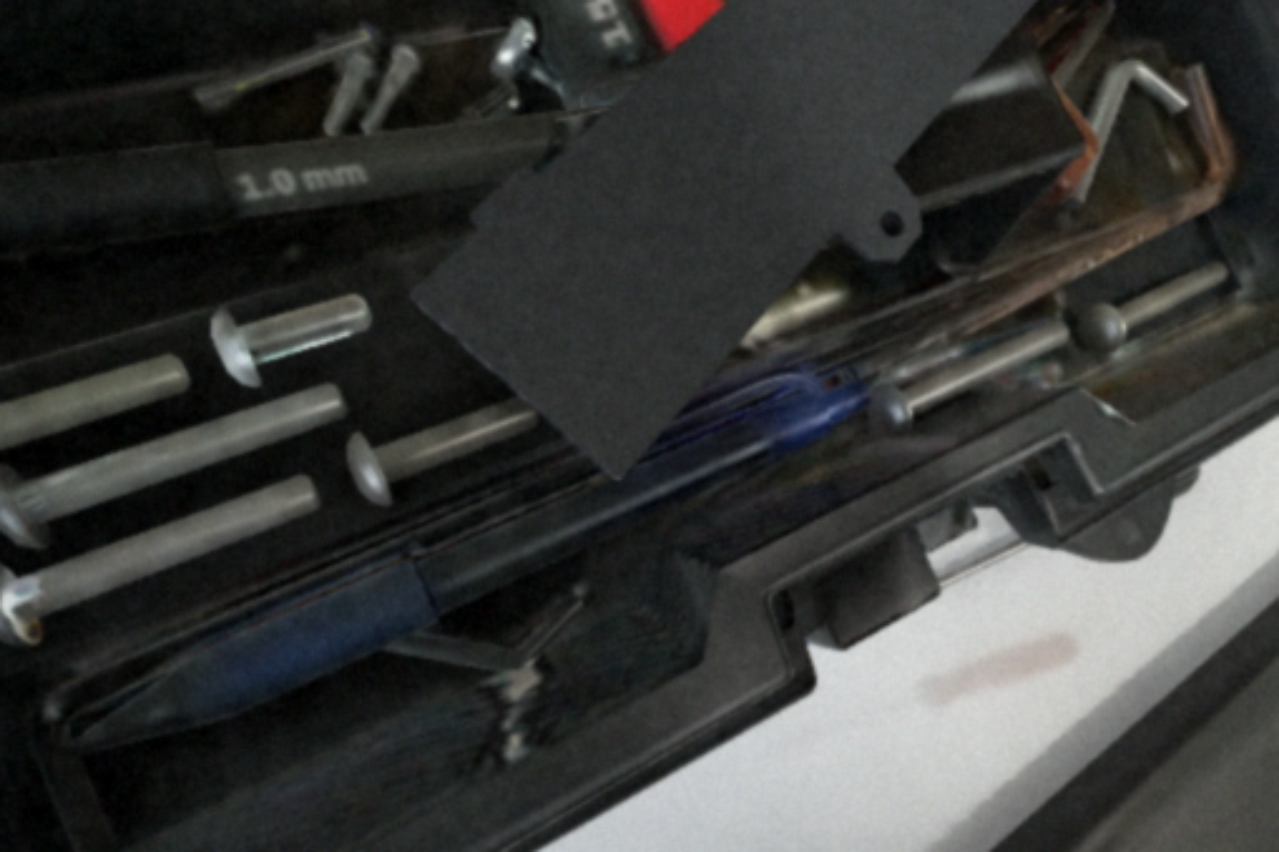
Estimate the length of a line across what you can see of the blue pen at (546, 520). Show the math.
Real size ≈ 12.7 cm
Opposite edges: (65, 750), (826, 387)
Apparent size = sqrt((826 - 65)^2 + (750 - 387)^2) = 843 px
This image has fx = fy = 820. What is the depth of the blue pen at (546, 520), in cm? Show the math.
Depth = focal length * real size / apparent size = 820 * 12.7 / 843 = 12.4 cm
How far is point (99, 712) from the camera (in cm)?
12.0
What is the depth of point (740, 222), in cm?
10.8
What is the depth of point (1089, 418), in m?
0.16
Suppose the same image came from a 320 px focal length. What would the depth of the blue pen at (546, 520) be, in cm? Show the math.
Depth = focal length * real size / apparent size = 320 * 12.7 / 843 = 4.8 cm
